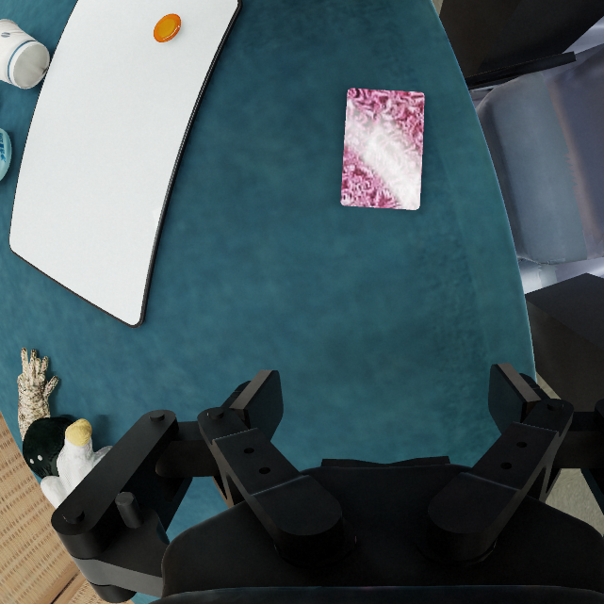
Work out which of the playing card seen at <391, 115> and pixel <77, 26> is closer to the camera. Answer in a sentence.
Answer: It's the playing card seen at <391, 115>.
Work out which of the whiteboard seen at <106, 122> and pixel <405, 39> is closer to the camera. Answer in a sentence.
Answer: It's pixel <405, 39>.
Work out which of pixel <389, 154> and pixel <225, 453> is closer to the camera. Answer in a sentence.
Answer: It's pixel <225, 453>.
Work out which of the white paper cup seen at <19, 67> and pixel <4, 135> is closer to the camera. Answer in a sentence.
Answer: It's the white paper cup seen at <19, 67>.
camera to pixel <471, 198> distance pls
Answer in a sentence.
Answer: It's about 9 inches away.
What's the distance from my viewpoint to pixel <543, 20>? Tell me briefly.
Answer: Roughly 10 inches from the viewpoint.
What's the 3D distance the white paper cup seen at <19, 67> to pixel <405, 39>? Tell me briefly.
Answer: Somewhere around 15 inches.
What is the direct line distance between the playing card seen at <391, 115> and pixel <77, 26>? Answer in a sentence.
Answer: I'd say 14 inches.
